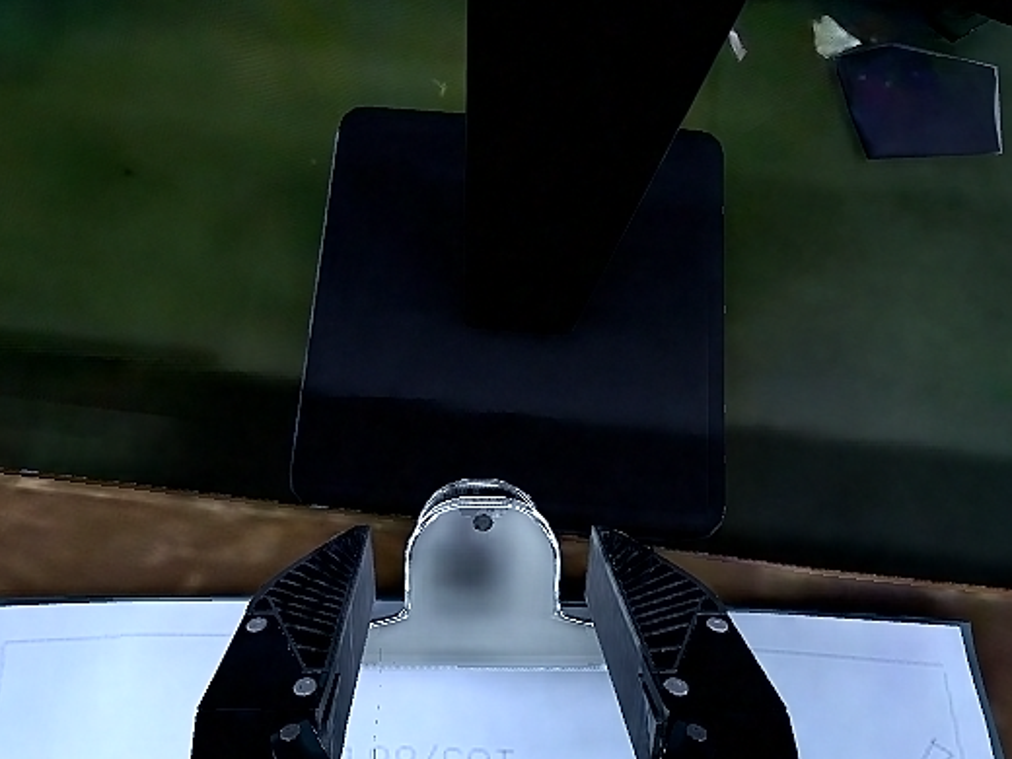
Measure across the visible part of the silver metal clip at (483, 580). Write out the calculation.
Actual size ≈ 6.6 cm
Endpoints: (483, 479), (483, 670)
Size in pixels = 670 - 479 = 191 px
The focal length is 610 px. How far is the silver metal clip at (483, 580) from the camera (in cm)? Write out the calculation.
Distance from the camera = focal length · actual size / size in pixels = 610 · 6.6 / 191 = 21.1 cm
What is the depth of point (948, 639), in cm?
20.7
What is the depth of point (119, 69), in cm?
119.3
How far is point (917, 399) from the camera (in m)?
1.061
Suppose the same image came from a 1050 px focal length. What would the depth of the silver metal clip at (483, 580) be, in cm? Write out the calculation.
Distance from the camera = focal length · actual size / size in pixels = 1050 · 6.6 / 191 = 36.3 cm
